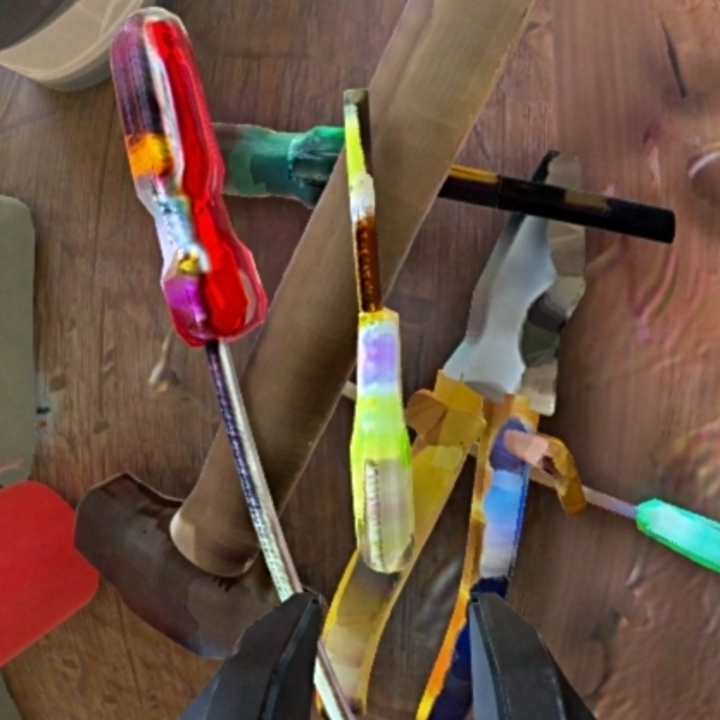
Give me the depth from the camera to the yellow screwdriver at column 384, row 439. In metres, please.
Roughly 0.13 m
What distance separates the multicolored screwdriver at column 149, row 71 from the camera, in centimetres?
Roughly 13 cm
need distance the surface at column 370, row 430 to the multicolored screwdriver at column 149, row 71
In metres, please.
Roughly 0.11 m
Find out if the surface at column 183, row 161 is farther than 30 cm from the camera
No
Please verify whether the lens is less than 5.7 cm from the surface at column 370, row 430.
No
